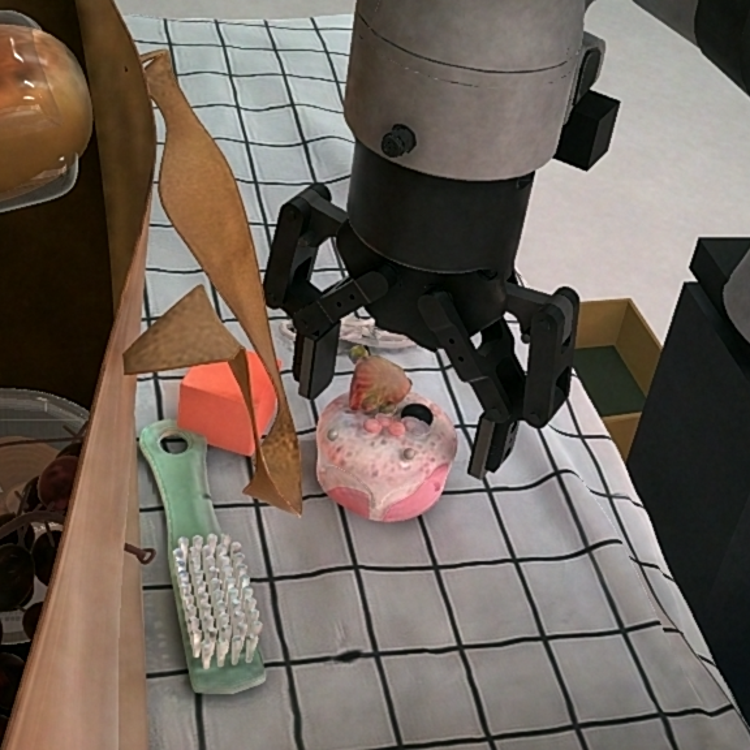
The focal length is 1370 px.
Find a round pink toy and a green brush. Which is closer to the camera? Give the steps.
Round pink toy: pixel (384, 478), depth ≈ 62.5 cm
Green brush: pixel (233, 637), depth ≈ 54.8 cm
Comparison: 54.8 < 62.5
Answer: green brush
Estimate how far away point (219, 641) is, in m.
0.545
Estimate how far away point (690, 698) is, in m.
0.591
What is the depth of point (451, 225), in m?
0.539
